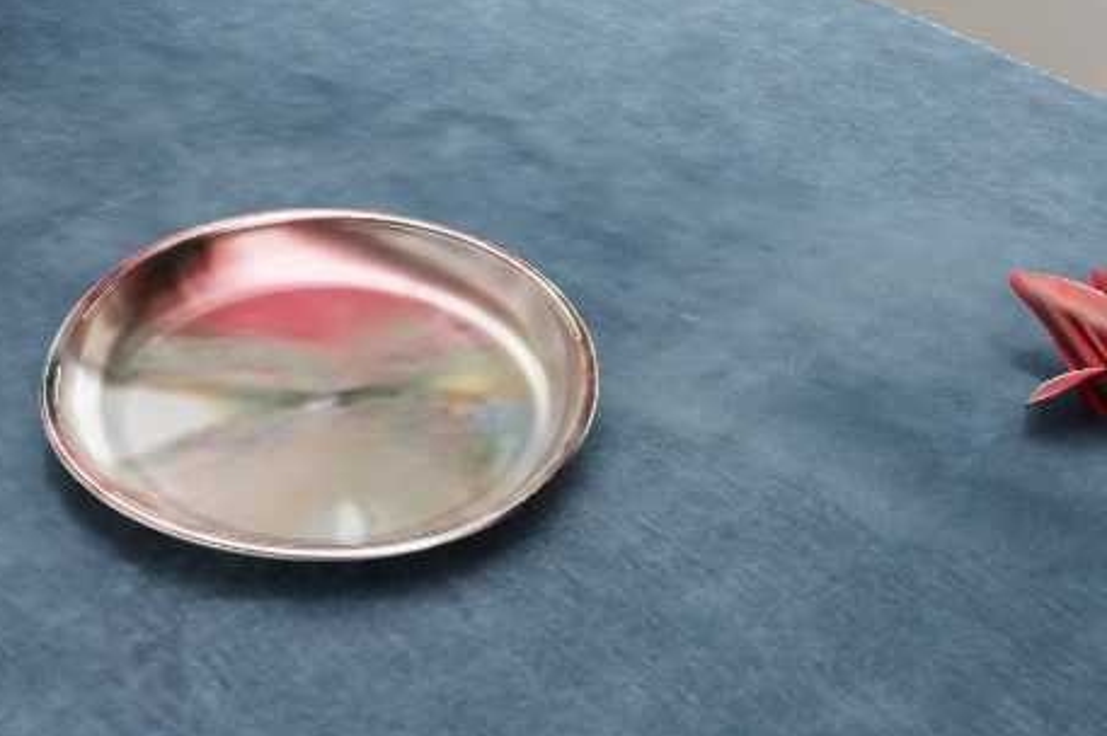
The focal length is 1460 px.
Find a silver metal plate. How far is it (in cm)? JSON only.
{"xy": [274, 330], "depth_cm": 38.1}
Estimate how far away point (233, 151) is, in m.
0.457
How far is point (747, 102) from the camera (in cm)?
50.2
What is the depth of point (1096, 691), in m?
0.300
